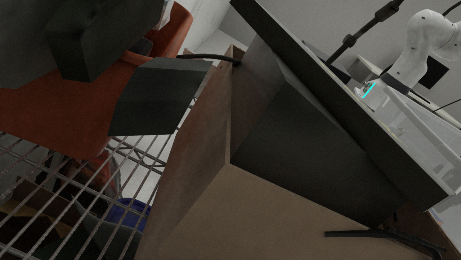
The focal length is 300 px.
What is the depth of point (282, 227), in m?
0.225
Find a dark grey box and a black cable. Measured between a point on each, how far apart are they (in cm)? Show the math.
Dark grey box: at (146, 101), depth ≈ 16.0 cm
Black cable: at (235, 60), depth ≈ 38.3 cm
Difference in the image plane ≈ 8.9 cm
Depth difference = 38.3 - 16.0 = 22.3 cm
Distance = √(difference in the image plane² + depth difference²) = √(8.9² + 22.3²) = 24.0 cm
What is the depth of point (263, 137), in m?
0.229
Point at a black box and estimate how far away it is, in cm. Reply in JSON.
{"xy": [353, 110], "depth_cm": 23.1}
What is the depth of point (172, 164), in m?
0.417
